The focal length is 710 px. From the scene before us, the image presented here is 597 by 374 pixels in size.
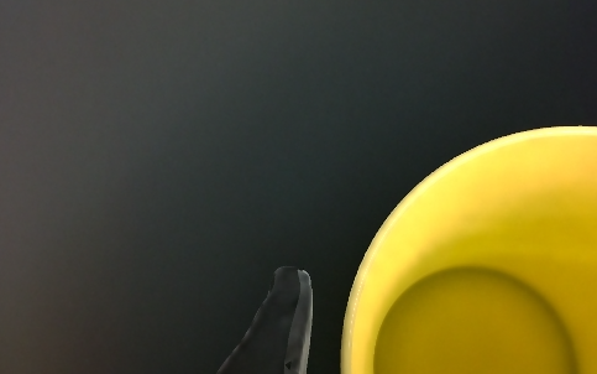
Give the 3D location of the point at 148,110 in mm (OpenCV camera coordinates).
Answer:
(-43, -22, 202)

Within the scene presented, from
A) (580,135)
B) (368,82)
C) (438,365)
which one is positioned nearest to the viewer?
(580,135)

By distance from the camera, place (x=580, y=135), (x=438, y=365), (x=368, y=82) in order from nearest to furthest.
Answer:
(x=580, y=135) → (x=438, y=365) → (x=368, y=82)

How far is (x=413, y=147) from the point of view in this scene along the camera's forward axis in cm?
19.9

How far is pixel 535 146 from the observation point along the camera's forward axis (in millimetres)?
116

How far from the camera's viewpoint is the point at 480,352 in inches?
7.16

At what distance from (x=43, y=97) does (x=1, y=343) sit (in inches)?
2.72

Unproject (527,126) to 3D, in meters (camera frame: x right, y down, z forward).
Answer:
(0.064, -0.017, 0.201)

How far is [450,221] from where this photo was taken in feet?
0.47

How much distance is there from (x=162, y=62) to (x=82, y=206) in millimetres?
47

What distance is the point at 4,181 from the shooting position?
19.7 cm

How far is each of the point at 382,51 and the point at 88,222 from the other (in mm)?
96

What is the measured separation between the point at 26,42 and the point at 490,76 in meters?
0.14

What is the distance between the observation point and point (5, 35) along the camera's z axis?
20.8cm

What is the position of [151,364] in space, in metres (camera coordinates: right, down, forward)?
(-0.038, 0.046, 0.185)

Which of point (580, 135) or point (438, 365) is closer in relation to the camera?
point (580, 135)

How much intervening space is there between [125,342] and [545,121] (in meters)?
0.13

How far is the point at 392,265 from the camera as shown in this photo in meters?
0.14

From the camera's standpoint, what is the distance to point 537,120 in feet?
0.66

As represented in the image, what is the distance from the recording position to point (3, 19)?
20.9cm

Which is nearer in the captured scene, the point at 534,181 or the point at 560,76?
the point at 534,181

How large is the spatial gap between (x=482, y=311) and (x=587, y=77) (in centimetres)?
7.5

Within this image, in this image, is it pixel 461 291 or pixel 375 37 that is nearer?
pixel 461 291
